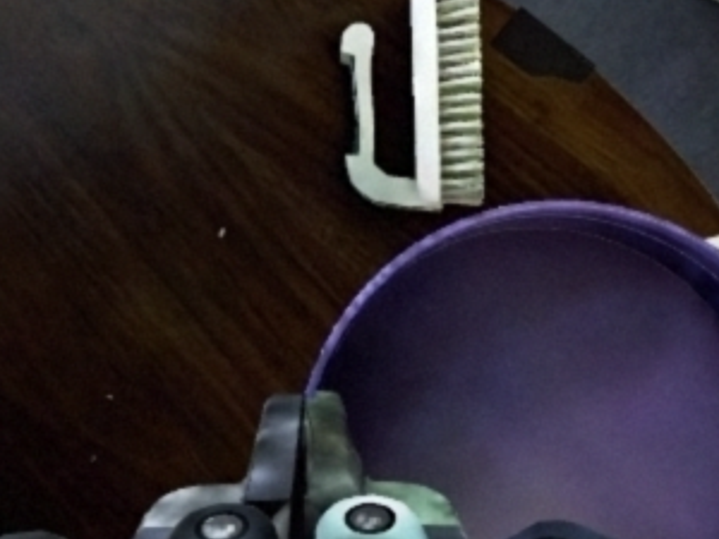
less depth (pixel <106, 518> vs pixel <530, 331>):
Pixel <530, 331>.
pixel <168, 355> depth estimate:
28.1 centimeters.
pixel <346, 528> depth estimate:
6.3 centimeters.
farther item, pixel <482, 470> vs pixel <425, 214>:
Pixel <425, 214>.
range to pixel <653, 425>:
12.1 centimeters.
